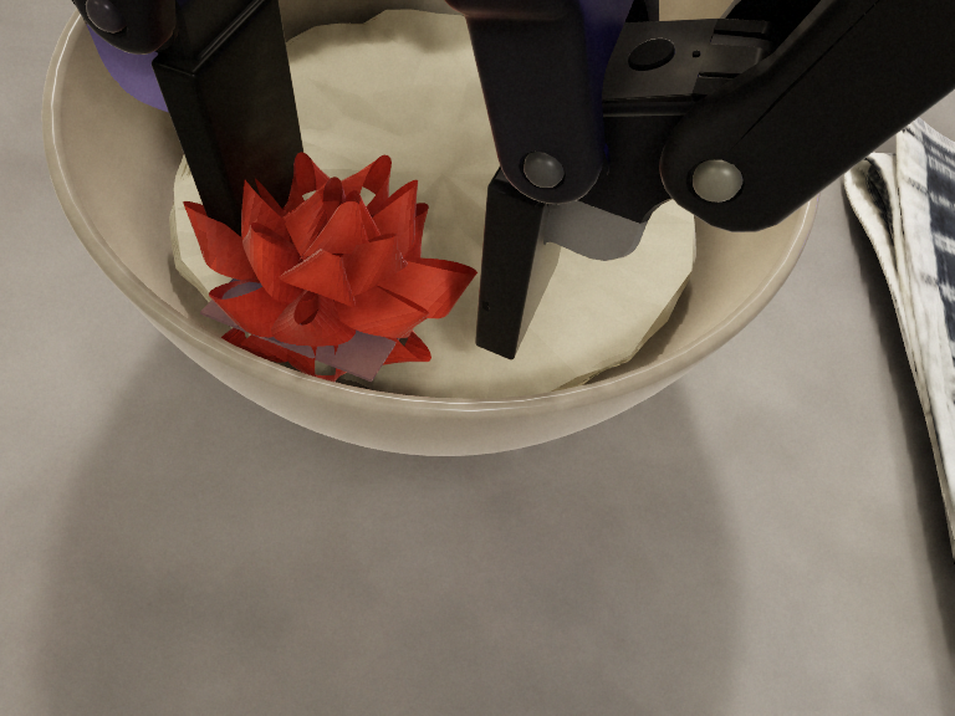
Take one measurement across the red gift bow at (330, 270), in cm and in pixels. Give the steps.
Actual size ~ 4.1 cm
Endpoints: (215, 319), (422, 232)
Size in the image = sqrt((422 - 215)**2 + (319 - 232)**2) = 225 px
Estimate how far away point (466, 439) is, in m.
0.126
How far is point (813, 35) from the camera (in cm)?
6.1
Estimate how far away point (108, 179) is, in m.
0.151
